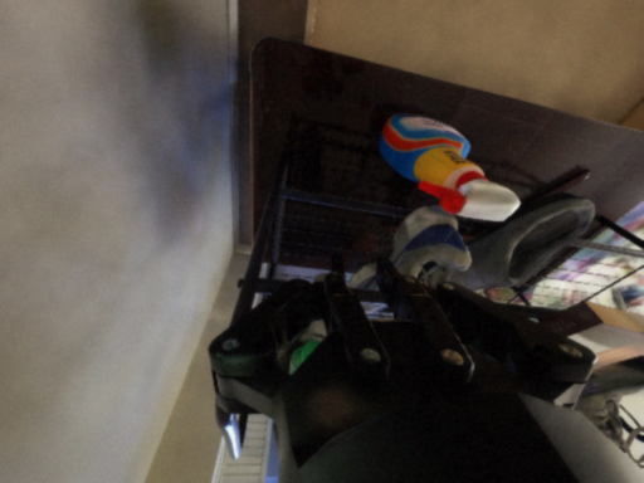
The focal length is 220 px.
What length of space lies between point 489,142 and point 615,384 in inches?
16.41

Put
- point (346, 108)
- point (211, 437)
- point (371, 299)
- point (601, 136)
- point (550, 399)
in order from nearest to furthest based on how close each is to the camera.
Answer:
point (550, 399)
point (371, 299)
point (346, 108)
point (601, 136)
point (211, 437)

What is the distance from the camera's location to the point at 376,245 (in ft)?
1.99

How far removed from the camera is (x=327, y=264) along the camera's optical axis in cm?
65.1

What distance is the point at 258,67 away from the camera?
0.35 m

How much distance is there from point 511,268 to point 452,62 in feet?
1.36

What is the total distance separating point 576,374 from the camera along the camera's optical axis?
0.244 feet

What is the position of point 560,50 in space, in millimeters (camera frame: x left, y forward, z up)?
(-466, 440, 373)

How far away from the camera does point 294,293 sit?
11.0cm

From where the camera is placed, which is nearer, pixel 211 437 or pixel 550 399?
pixel 550 399

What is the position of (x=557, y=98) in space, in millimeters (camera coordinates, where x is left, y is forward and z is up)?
(-518, 494, 313)

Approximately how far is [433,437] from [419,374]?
42 mm

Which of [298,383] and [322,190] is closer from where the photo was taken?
[298,383]

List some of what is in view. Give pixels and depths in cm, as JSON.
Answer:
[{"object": "black metal shoe rack", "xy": [264, 287], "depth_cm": 20.4}, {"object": "blue cleaner spray bottle", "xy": [411, 142], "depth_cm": 31.4}]

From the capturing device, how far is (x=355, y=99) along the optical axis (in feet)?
1.25

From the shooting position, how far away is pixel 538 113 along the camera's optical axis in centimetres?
40.5

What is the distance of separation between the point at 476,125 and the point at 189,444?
51.65 inches

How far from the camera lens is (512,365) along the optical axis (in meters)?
0.08
